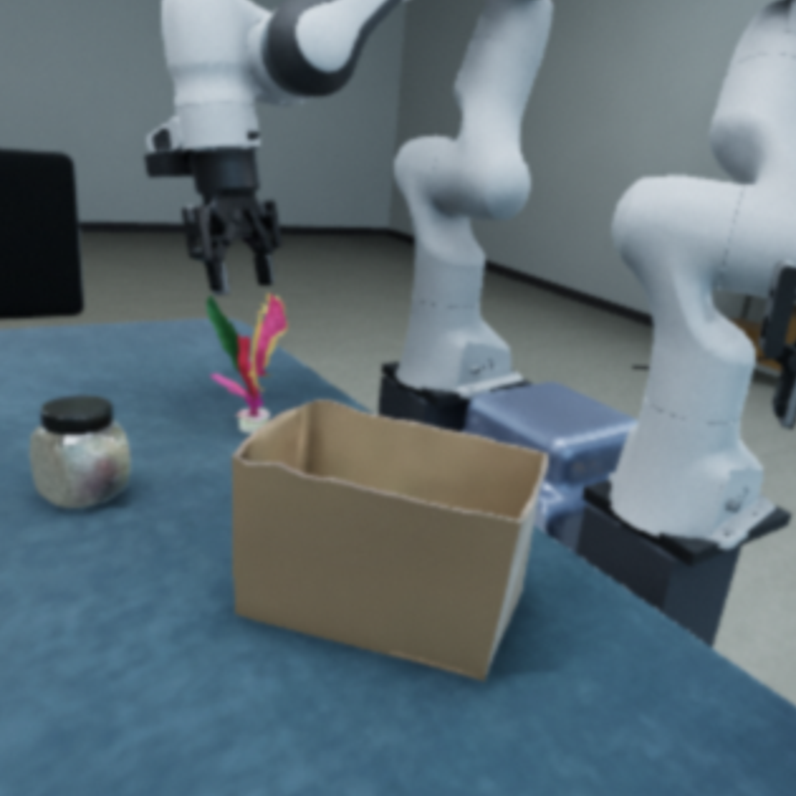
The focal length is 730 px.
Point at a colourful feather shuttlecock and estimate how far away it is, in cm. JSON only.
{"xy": [271, 332], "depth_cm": 92.0}
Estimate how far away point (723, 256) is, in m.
0.742
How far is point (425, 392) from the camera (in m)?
1.179
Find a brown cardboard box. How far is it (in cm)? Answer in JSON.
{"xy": [334, 473], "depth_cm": 70.6}
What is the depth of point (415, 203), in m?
1.142
